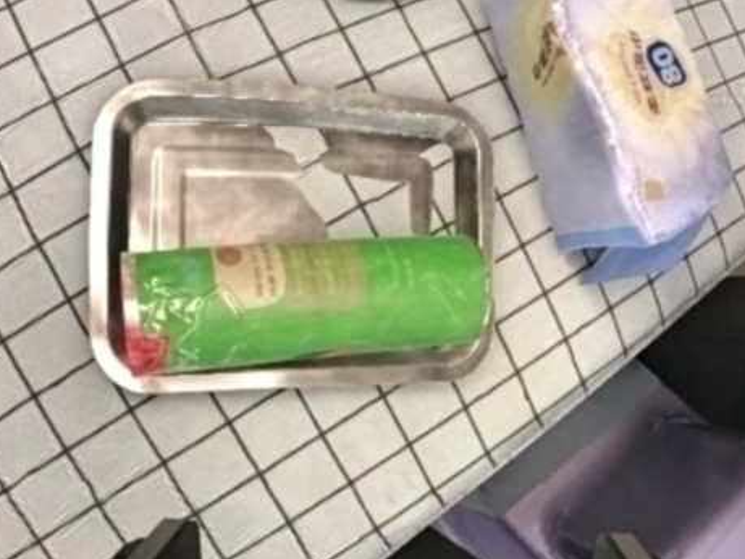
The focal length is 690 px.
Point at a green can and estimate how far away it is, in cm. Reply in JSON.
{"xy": [189, 325], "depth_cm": 33.4}
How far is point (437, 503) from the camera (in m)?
0.47
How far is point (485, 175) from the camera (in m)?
0.44
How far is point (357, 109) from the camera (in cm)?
40.6
